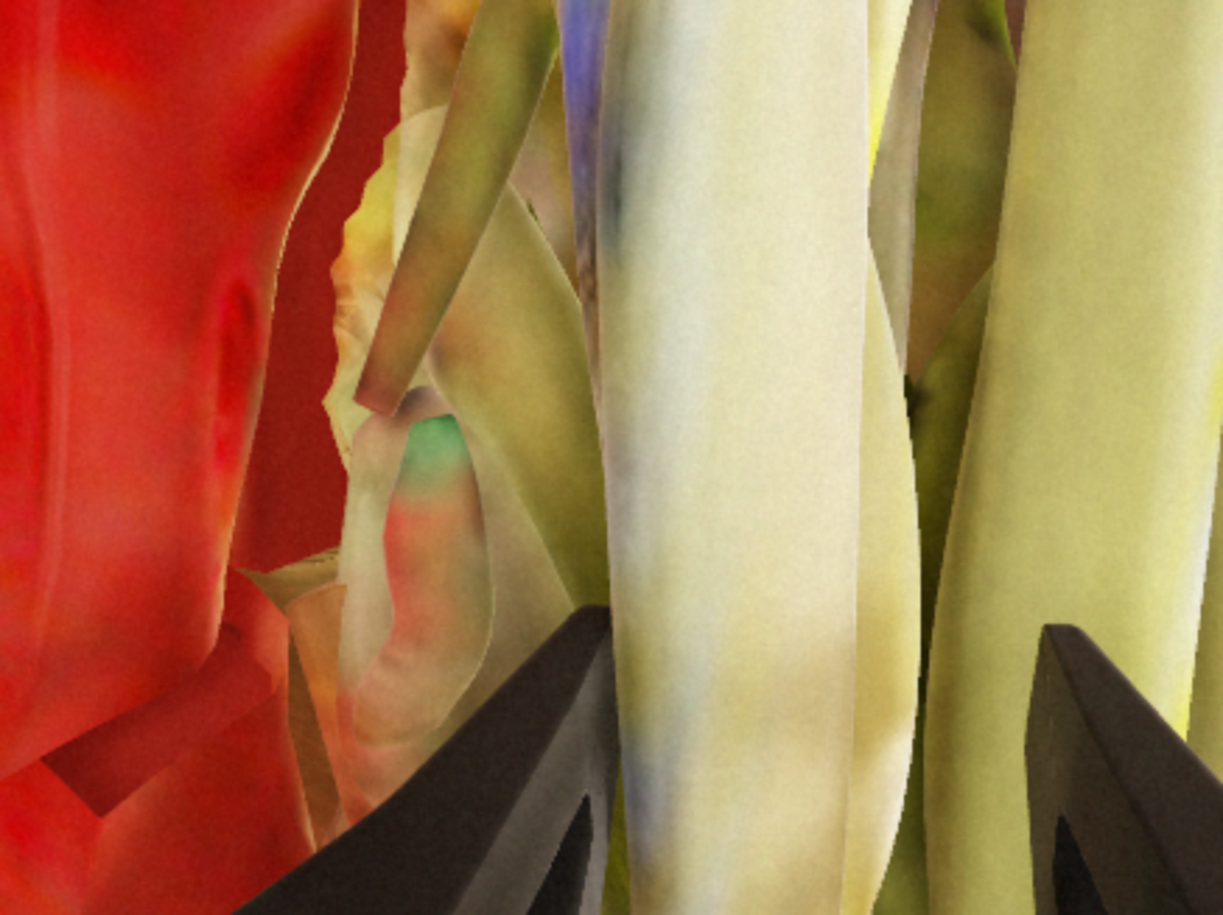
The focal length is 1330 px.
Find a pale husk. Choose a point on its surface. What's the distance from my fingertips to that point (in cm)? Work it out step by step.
Where the fingertips would meet: at (826, 670), depth ~ 11.1 cm
Pale husk: at (785, 239), depth ~ 9.3 cm
Forward = object depth - fingertip depth = 9.3 - 11.1 = -1.8 cm
Right of the fingertips ~ -0.3 cm
Down from the fingertips ~ -3.5 cm
Straight-line distance = sqrt(forward**2 + right**2 + down**2) = sqrt((-1.8)**2 + (-0.3)**2 + (-3.5)**2) = 3.9 cm
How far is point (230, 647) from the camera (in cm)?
13.8
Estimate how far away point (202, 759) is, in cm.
11.7
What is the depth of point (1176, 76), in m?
0.12
